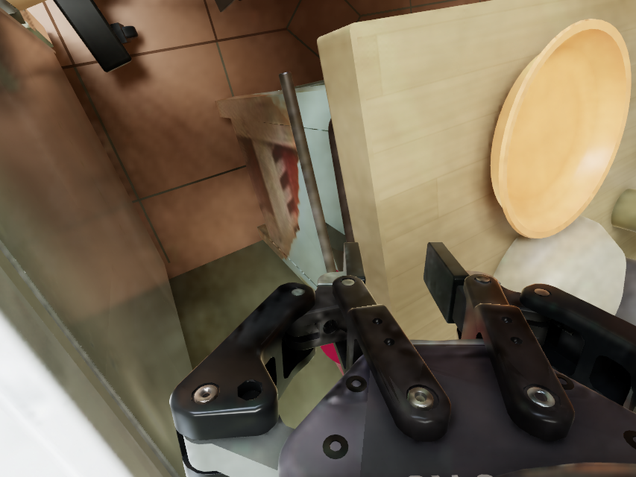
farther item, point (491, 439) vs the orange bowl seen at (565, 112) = orange bowl seen at (565, 112)
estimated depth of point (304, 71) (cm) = 109.9
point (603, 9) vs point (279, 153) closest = point (603, 9)
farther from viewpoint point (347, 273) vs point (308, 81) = point (308, 81)
